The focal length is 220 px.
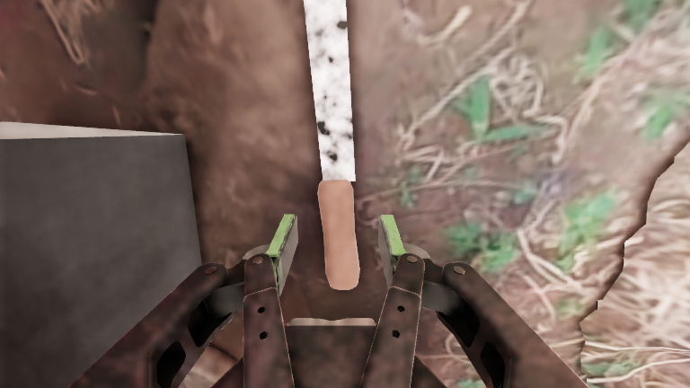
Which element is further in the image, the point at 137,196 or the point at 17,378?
the point at 137,196

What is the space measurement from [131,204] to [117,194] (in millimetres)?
10

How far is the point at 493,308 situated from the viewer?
7.7cm

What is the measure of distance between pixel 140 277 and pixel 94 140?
0.084m

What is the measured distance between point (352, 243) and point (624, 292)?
203mm

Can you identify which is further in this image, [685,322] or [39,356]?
[685,322]

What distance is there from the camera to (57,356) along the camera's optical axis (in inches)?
3.92

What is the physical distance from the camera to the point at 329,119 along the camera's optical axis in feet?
0.475

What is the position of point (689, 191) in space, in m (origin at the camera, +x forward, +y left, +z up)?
(0.137, -0.214, 0.001)

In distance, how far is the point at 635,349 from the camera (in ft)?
0.546

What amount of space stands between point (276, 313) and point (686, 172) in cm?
24.8

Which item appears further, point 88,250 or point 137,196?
point 137,196

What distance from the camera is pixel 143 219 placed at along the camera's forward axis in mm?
137

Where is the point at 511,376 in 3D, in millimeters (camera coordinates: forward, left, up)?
(60, -45, -50)

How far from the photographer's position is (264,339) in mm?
65

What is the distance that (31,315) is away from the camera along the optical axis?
90 millimetres

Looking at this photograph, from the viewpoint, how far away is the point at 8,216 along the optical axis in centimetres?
8.2

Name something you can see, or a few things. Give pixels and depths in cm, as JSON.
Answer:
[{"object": "knife", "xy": [340, 168], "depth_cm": 15.4}]
